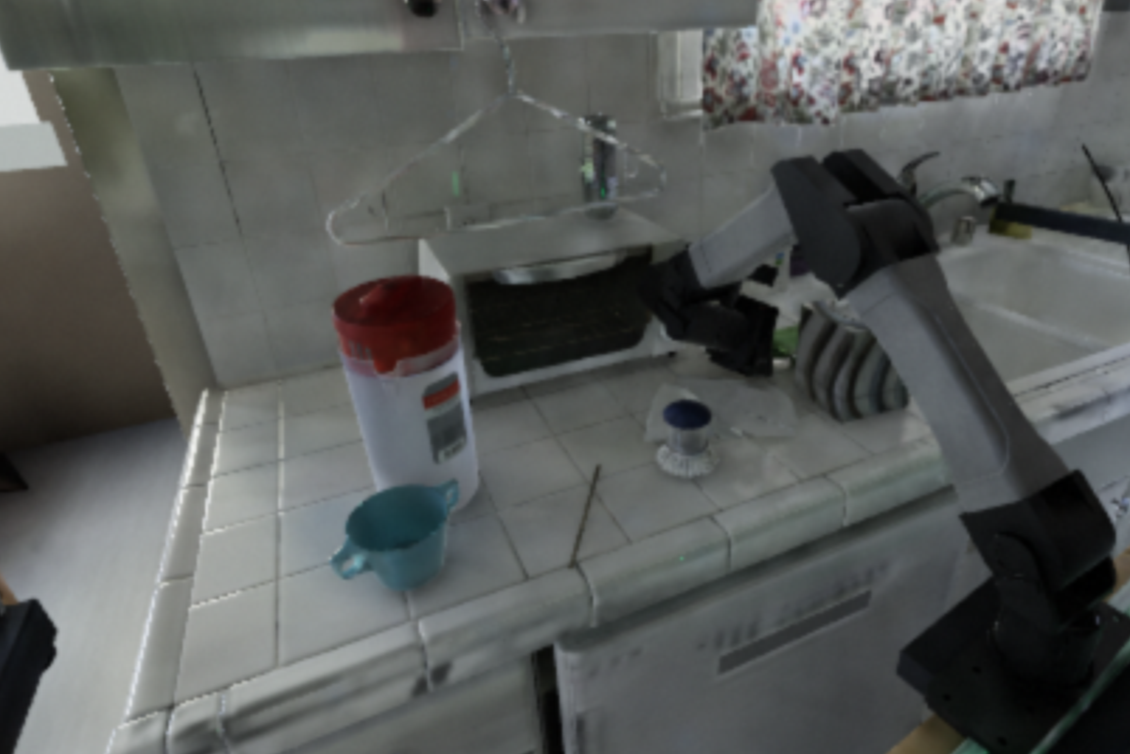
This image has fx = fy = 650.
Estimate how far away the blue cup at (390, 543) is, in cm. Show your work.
Actual size ~ 9.9 cm
Opposite edges: (380, 585), (405, 484)
Size in pixels = sqrt((405 - 380)**2 + (585 - 484)**2) = 104 px
Distance = focal length * actual size / size in pixels = 650 * 9.9 / 104 = 61.9 cm
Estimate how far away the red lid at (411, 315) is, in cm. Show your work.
Actual size ~ 11.4 cm
Opposite edges: (340, 339), (455, 301)
Size in pixels = sqrt((455 - 340)**2 + (339 - 301)**2) = 121 px
Distance = focal length * actual size / size in pixels = 650 * 11.4 / 121 = 61.2 cm
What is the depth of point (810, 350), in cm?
90.1
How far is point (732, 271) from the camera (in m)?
0.70
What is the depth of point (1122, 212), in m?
1.67
